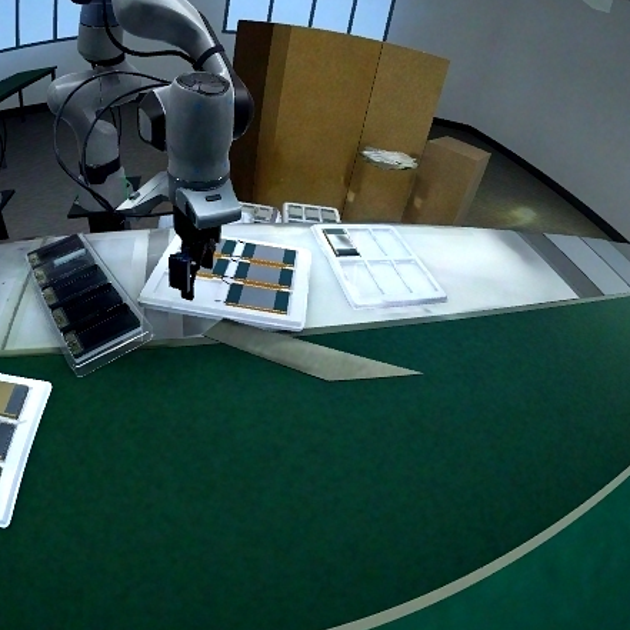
Operator: please estimate depth for the full white tray at pixel (7, 493)
Reply in plain English.
Robot: Measured from the camera, the full white tray at pixel (7, 493) is 373 mm away.
Operator: I need to know: is the clear plastic tray at pixel (102, 355) nearer the camera than the brown cardboard boxes at pixel (322, 95) is? Answer yes or no.
Robot: Yes.
Operator: How far from the camera would you say point (500, 372) is? Reply in plain English.
Robot: The distance from the camera to point (500, 372) is 740 mm.
Operator: How much further away from here is point (135, 226) than point (193, 136)? Reply in plain English.
Robot: The depth of point (135, 226) minus the depth of point (193, 136) comes out to 1762 mm.
